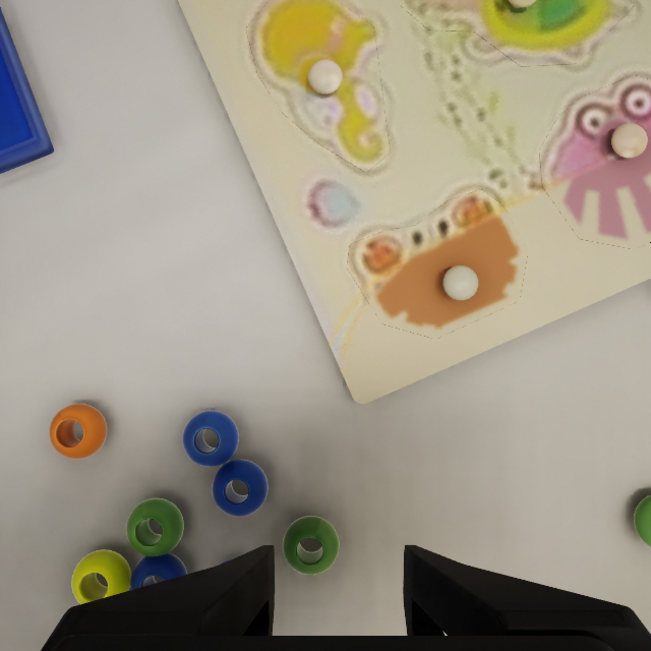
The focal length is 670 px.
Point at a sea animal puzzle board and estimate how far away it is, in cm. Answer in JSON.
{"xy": [440, 140], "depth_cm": 23.7}
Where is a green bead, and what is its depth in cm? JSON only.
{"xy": [291, 536], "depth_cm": 22.2}
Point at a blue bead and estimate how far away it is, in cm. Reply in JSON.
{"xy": [200, 458], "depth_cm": 22.3}
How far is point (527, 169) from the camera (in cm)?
23.6
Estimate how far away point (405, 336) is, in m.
0.233
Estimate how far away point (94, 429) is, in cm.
22.6
